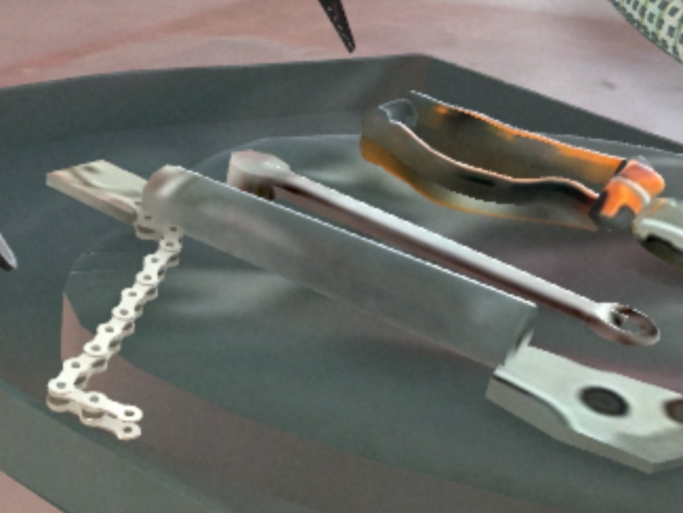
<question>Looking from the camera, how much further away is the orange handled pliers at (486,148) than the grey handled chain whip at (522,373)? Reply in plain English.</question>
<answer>It's 6 inches farther away.</answer>
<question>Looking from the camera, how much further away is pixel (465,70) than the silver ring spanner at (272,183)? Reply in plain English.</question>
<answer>It's 8 inches farther away.</answer>
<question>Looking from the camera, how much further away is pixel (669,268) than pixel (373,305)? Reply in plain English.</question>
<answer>It's 3 inches farther away.</answer>
